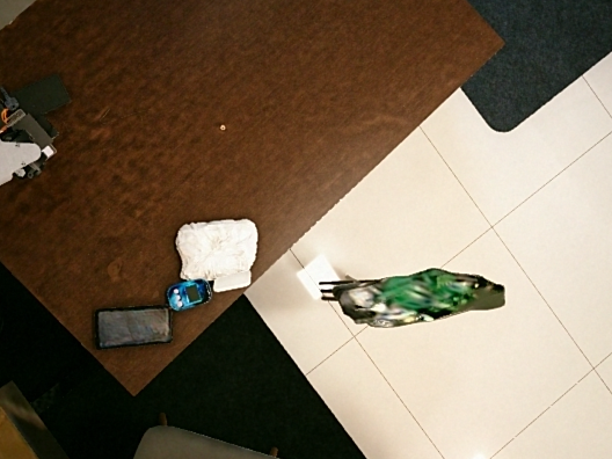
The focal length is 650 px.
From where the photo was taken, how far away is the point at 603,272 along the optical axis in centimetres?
230.8

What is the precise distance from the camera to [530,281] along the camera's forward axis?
225.7 centimetres

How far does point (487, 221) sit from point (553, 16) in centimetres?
77.2

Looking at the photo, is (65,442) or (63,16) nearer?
(63,16)

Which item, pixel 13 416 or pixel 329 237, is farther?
pixel 329 237

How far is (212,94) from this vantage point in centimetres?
135.2

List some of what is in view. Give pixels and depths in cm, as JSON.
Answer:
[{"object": "dark card holder", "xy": [56, 95], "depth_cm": 128.9}, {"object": "smartphone", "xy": [128, 320], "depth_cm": 128.4}]

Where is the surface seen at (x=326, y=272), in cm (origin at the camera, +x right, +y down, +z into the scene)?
(6.5, 14.1, 213.0)

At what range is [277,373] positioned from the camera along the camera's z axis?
2079mm

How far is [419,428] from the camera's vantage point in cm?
215.9

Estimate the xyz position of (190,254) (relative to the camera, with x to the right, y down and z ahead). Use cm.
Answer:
(-23.1, 5.0, 130.2)

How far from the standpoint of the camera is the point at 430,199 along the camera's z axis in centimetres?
220.8

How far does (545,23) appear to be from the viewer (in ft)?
7.592

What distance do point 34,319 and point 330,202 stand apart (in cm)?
109.5

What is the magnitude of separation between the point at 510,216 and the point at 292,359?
0.891 m

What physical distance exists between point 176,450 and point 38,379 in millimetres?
633

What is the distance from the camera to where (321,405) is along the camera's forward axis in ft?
6.888

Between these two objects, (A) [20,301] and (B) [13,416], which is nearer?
(B) [13,416]
